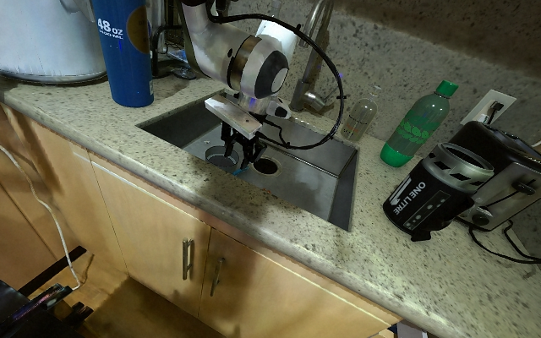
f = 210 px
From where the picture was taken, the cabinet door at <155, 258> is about 0.695 meters away.
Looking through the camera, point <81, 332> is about 0.388 meters away.
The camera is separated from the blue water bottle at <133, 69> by 0.481 meters.
